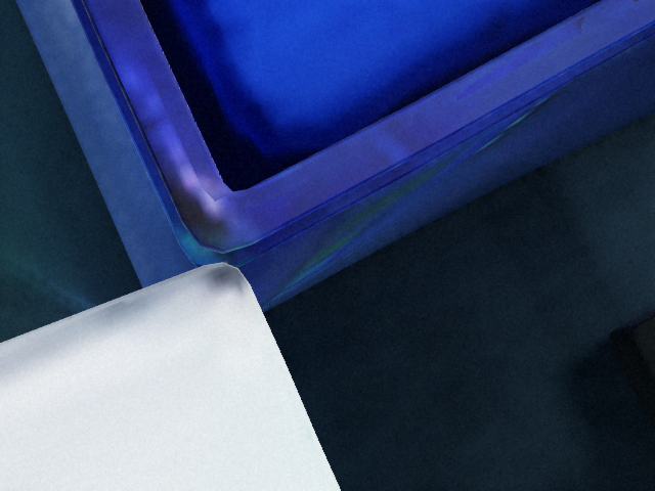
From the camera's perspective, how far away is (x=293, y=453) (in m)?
0.226

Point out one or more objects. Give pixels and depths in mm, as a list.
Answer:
- blue plastic crate (419, 175): 412 mm

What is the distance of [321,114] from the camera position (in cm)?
33.1

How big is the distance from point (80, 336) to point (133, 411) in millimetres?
20

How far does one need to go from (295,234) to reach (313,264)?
0.748 ft

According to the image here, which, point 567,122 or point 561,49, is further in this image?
point 567,122

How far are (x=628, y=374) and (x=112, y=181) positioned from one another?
0.501 metres

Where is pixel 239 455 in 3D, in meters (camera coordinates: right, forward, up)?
(-0.019, 0.224, -0.046)

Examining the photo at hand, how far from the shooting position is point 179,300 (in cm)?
22.7

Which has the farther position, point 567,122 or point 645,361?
point 645,361

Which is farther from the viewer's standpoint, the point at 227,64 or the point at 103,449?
the point at 227,64

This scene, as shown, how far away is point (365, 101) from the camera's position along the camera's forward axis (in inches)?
13.24

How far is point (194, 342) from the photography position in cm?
22.6

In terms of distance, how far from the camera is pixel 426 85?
367mm

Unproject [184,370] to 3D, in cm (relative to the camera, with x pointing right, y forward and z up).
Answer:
(-3.2, 22.5, -2.8)

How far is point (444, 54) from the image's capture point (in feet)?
1.136

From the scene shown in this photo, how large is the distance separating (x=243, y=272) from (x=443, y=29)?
0.116 m

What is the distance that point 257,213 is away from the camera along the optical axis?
0.273 meters
